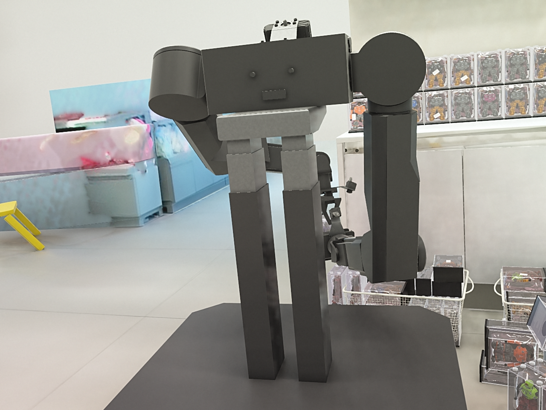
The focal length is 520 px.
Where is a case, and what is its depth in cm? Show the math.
Pixel: (459, 105)
Edges: (462, 88), (463, 122)
Apparent size = √((463 - 462)² + (122 - 88)²) = 34 px
Real size ≈ 11.5 cm
Distance = focal length × real size / apparent size = 520 × 11.5 / 34 = 175.9 cm
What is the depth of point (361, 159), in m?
1.708
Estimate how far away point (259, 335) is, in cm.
93.8
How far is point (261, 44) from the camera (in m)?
0.910
